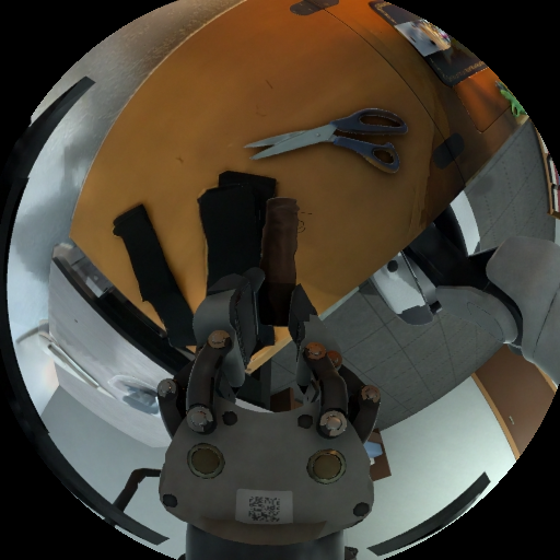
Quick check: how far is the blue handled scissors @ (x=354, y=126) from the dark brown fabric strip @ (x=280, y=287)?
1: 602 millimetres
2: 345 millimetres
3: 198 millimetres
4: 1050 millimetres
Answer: 3
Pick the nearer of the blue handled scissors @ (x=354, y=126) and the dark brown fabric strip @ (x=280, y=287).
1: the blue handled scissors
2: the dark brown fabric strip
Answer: 2
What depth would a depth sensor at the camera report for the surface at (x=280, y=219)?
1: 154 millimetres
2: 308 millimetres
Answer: 1
